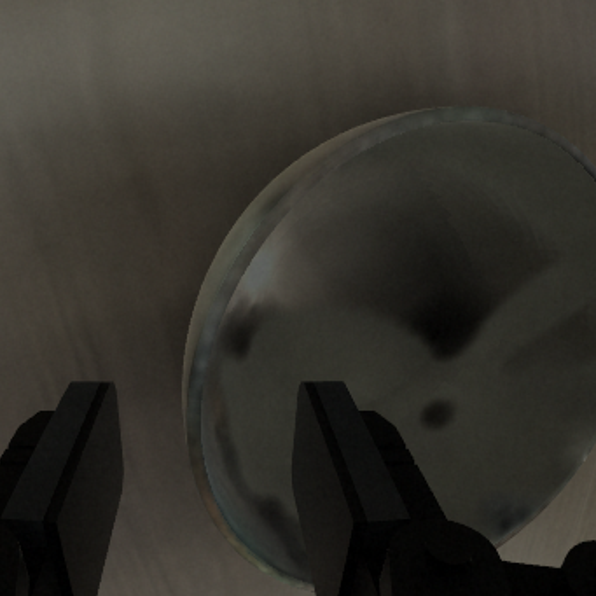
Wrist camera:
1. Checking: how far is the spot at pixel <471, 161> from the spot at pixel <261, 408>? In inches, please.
3.3 in
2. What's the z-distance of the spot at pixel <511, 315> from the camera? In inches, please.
6.3 in
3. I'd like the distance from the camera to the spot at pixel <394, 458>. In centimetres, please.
7.4 cm
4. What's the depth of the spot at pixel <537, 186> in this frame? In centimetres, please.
12.7 cm
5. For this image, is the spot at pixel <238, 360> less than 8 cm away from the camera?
no
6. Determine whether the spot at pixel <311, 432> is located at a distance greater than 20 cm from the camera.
no
